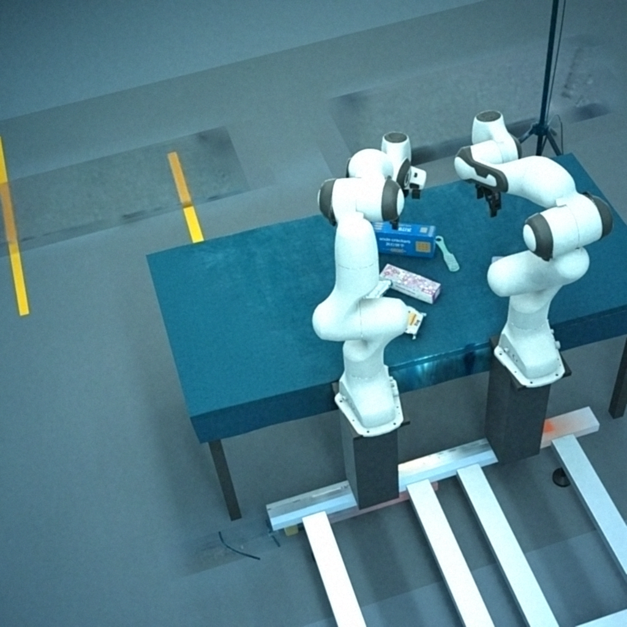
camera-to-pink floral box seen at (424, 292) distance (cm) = 310
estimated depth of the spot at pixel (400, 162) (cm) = 287
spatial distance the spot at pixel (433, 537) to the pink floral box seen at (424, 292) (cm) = 79
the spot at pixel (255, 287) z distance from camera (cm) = 323
